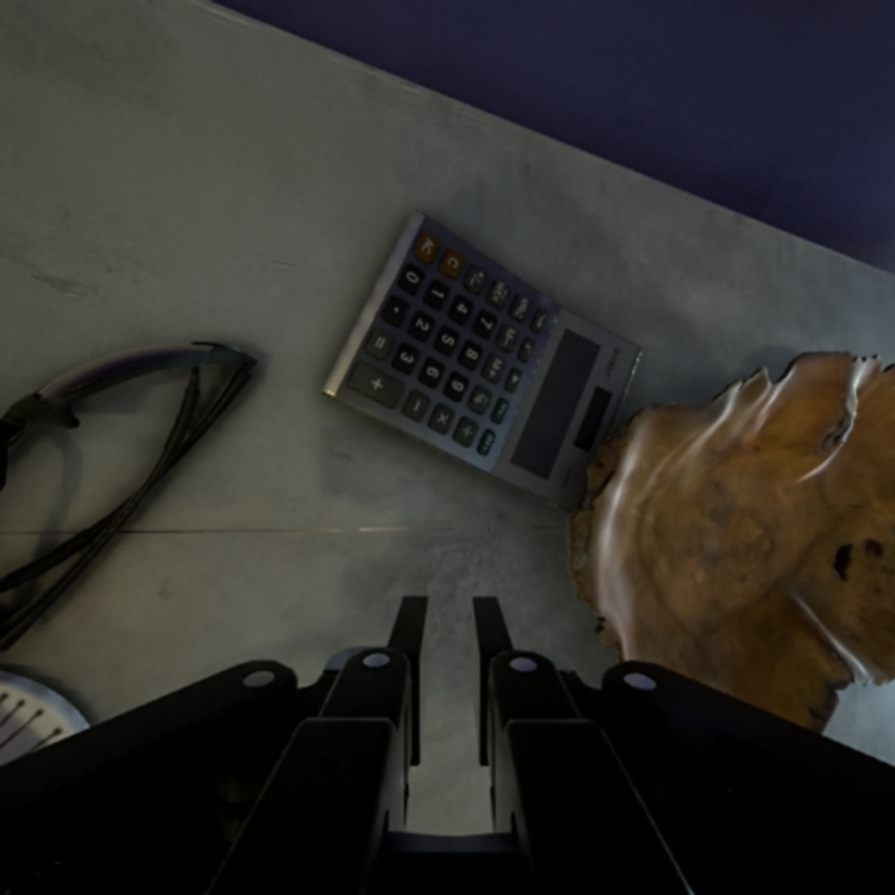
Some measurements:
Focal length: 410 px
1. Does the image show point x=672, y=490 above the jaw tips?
Yes.
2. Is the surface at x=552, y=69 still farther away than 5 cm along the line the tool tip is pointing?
yes
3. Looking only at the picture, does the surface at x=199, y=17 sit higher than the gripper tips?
Yes.
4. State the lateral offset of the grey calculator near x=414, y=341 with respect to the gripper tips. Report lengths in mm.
17 mm left or so.
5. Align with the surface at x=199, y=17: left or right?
From what I can see, left.
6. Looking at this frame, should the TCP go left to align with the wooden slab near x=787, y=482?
no
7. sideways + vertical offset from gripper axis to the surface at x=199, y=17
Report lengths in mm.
In the gripper's own frame, pointing the fingers straight at the surface at x=199, y=17 calls for a shift of 104 mm left and 233 mm up.
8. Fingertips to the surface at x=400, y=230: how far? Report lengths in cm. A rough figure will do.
About 18 cm from the surface at x=400, y=230.
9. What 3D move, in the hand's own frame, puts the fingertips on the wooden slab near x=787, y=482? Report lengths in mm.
It's 232 mm right, 32 mm up and 167 mm forward in the gripper's frame.
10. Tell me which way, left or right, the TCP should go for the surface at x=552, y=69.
Right.
